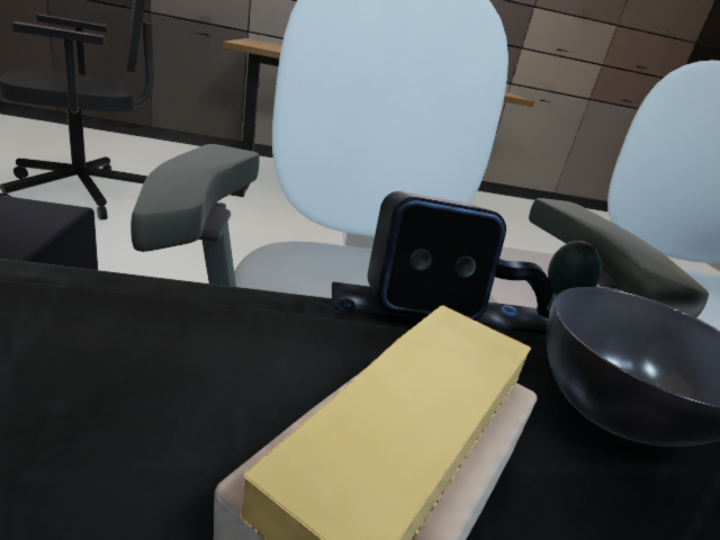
Q: Please tell me the depth of the dark gray bowl seen at 674,374 as seen from the camera. I need it in millimeters. Answer in a sentence.
A: The z-distance from the camera to the dark gray bowl seen at 674,374 is 166 mm.
Q: Between the spot at pixel 390,263 and the yellow block seen at 396,429, which is at greater depth? Answer in a sentence.
A: Measured from the camera, the farther of the spot at pixel 390,263 and the yellow block seen at 396,429 is the spot at pixel 390,263.
Q: Taking 280 mm as the threshold, is the spot at pixel 600,536 beyond it from the camera?
A: No.
Q: Distance of the yellow block seen at 396,429 relative to the dark gray bowl seen at 674,374 (millimeters)? Answer in a sentence.
A: The direct distance between the dark gray bowl seen at 674,374 and the yellow block seen at 396,429 works out to 130 mm.
Q: i need the depth for the spot at pixel 20,298
I need it in millimeters. Answer in a sentence.
A: The spot at pixel 20,298 appears at a camera distance of 158 mm.
Q: How far off is the spot at pixel 251,527 from whoever took this picture (millimeters)? Tell me briefly.
A: The depth of the spot at pixel 251,527 is 76 mm.
